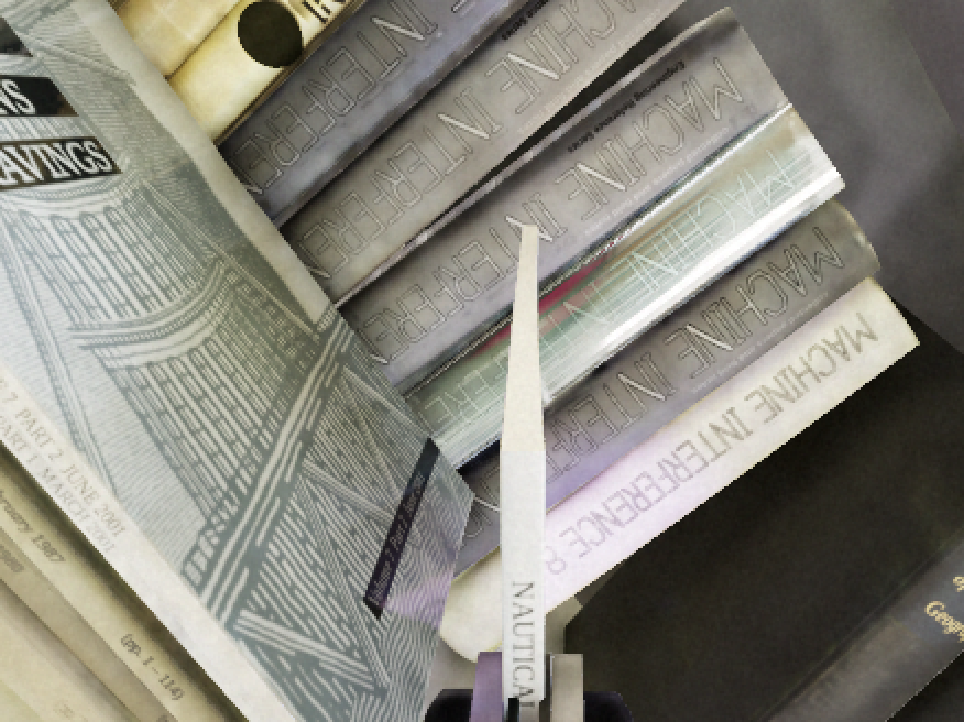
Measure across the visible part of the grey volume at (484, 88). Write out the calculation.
Physical span ≈ 3.8 cm
Edges: (461, 61), (528, 138)
Span in the image = √((528 − 461)² + (138 − 61)²) = 102 px
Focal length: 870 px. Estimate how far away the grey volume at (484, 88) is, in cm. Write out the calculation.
Depth = focal length × physical span ÷ span in the image = 870 × 3.8 ÷ 102 = 32.4 cm
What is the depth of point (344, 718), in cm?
20.9
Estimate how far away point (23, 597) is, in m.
0.199
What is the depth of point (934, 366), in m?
0.391
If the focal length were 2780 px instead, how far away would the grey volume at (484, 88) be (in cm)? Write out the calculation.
Depth = focal length × physical span ÷ span in the image = 2780 × 3.8 ÷ 102 = 103.6 cm
